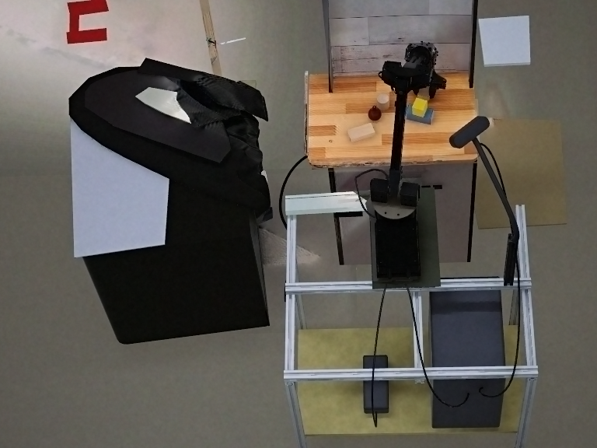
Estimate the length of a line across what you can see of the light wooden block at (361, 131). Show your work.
Real size: about 6.3 cm
Endpoints: (348, 136), (373, 128)
Size in pixels = sqrt((373 - 348)^2 + (136 - 128)^2) = 26 px
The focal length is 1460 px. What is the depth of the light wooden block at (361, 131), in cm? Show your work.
Depth = focal length * real size / size in pixels = 1460 * 6.3 / 26 = 353.8 cm
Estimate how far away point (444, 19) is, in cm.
331.9
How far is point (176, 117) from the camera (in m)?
3.480
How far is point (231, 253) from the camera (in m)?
3.440
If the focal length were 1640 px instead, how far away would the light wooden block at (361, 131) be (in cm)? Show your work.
Depth = focal length * real size / size in pixels = 1640 * 6.3 / 26 = 397.4 cm
